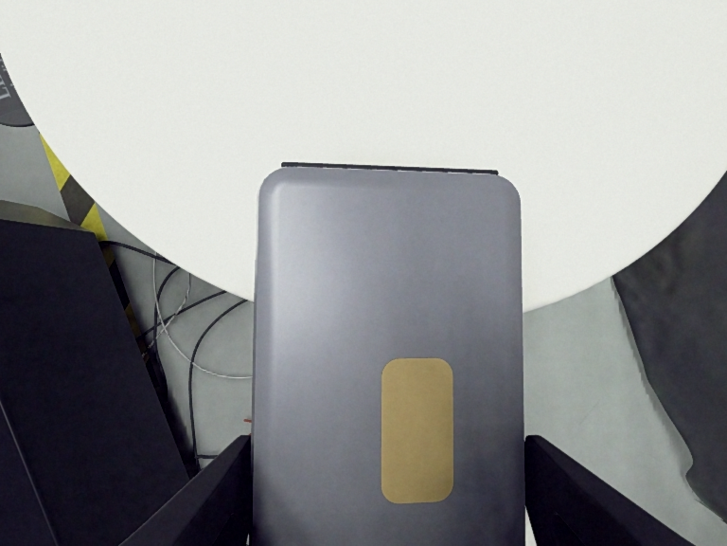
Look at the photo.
How far is the dark grey box near column 390, row 391 from the surface at column 202, row 137? Tell me briefly.
Roughly 10.6cm.
Could you estimate how far the surface at column 438, row 358 is from the camera? Tell me briefly.
About 8.0cm.
between the dark grey box near column 390, row 391 and the surface at column 610, row 341 which is further from camera
Tell me briefly.
I think the surface at column 610, row 341.
Camera-to-surface at column 515, row 454 range? Tell me briefly.
It's about 8.1cm away.
